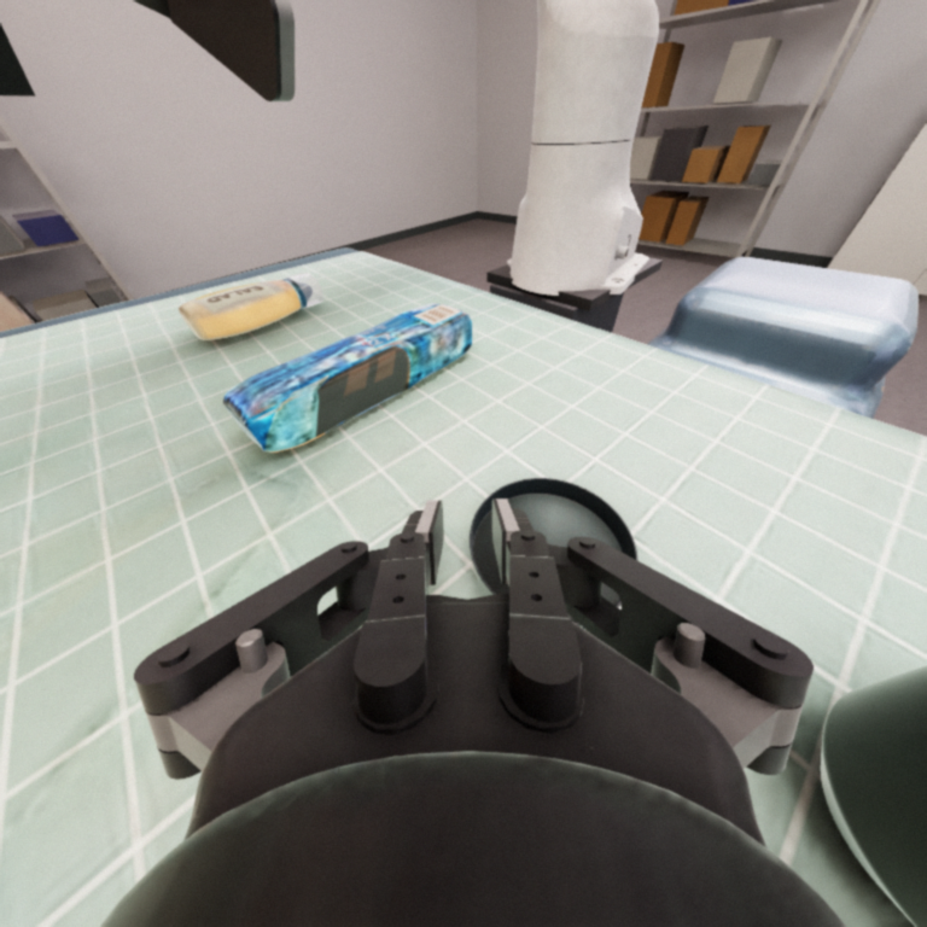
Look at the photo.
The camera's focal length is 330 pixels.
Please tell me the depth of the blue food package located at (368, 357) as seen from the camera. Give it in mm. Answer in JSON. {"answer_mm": 253}
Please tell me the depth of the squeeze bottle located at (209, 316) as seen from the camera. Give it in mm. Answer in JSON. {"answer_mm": 352}
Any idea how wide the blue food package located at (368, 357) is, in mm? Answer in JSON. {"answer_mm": 64}
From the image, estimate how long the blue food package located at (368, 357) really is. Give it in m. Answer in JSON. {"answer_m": 0.209}
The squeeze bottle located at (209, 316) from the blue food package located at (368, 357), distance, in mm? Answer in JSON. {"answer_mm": 236}
